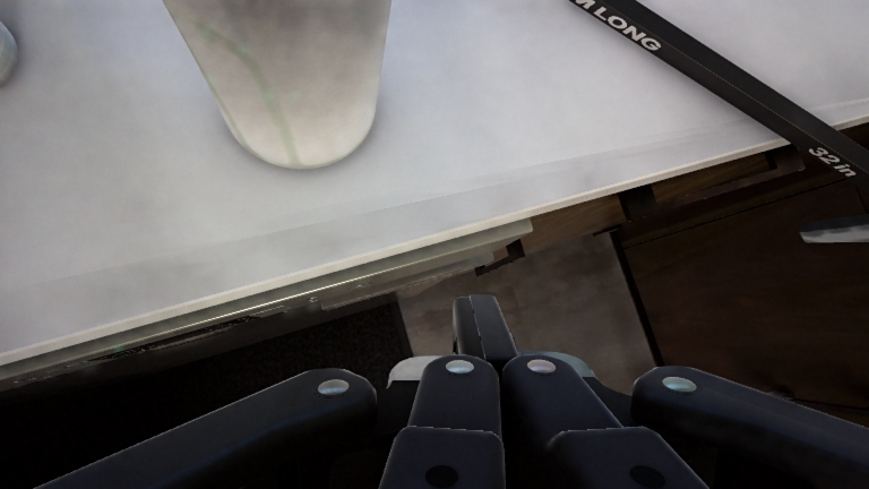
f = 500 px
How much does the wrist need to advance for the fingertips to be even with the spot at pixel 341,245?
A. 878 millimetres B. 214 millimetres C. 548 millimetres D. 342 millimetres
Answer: B.
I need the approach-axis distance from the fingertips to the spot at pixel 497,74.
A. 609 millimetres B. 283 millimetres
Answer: B.
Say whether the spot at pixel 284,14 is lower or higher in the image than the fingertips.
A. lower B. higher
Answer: B.
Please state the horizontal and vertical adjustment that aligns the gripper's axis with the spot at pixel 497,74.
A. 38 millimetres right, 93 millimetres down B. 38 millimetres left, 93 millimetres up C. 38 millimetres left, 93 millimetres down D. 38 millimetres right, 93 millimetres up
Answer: D.
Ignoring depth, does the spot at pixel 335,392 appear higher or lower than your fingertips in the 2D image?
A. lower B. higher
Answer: A.
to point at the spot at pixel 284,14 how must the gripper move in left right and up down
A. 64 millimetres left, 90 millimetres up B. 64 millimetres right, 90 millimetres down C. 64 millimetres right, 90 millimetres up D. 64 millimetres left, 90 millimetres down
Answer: A.
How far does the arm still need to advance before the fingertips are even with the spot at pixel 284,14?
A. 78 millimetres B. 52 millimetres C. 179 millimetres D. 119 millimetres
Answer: A.
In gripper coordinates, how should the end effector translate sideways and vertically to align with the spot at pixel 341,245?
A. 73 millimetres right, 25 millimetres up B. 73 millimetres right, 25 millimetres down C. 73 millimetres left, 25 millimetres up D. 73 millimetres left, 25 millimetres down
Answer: D.
